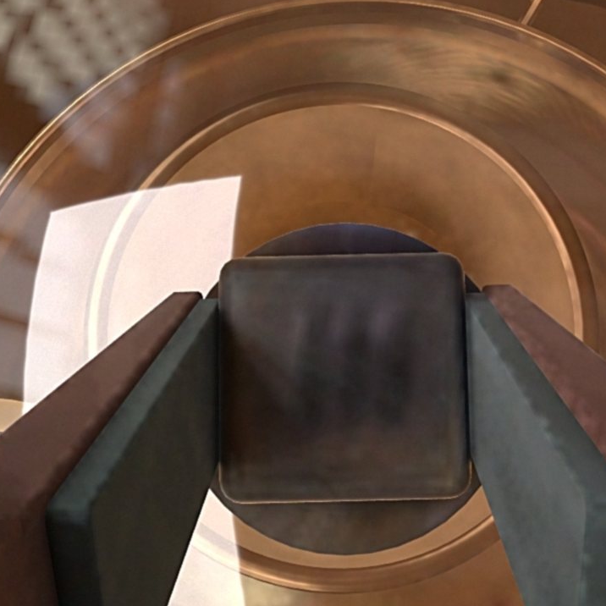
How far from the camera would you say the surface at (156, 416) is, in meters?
0.069 meters
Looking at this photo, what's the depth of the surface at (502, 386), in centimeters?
7.8 centimeters
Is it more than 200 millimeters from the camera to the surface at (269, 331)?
no
